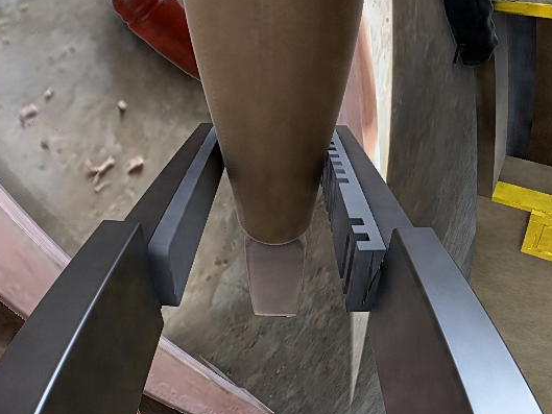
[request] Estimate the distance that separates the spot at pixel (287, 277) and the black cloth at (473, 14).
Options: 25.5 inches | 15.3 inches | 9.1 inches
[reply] 25.5 inches
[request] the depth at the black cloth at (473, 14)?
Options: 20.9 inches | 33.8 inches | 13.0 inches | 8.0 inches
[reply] 20.9 inches
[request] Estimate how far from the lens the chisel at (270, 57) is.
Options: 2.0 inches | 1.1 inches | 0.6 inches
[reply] 2.0 inches
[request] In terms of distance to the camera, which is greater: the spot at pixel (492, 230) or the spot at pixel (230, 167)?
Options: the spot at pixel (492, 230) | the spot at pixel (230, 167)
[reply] the spot at pixel (492, 230)
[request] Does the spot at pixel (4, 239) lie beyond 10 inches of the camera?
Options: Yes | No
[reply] No
